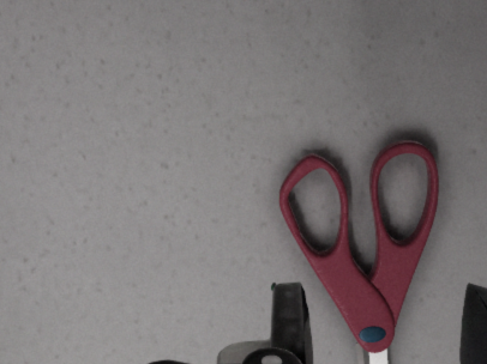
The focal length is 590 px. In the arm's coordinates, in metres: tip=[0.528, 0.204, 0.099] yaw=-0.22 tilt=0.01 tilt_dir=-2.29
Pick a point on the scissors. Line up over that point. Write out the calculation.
Scissors: at (368, 298)
Where the gripper would land: (337, 205)
Offset right in the image ≈ 0.015 m
Offset up in the image ≈ -0.041 m
Image right, in the arm's axes = (cos(yaw), sin(yaw)) = (cos(-0.22), sin(-0.22)) = (0.976, -0.218)
Image up, in the arm's axes = (-sin(yaw), cos(yaw)) = (0.218, 0.976)
Move = offset right × image right + offset up × image up = 0.015 × (0.976, -0.218) + (-0.041) × (0.218, 0.976) = (0.006, -0.043) m
Goal = tip + move = (0.528, 0.204) + (0.006, -0.043) = (0.534, 0.161) m
Length of the move = √(0.006² + (-0.043)²) = 0.043 m
Lined up before the move (within 0.02 m)? 0.043 ≥ 0.02, so no
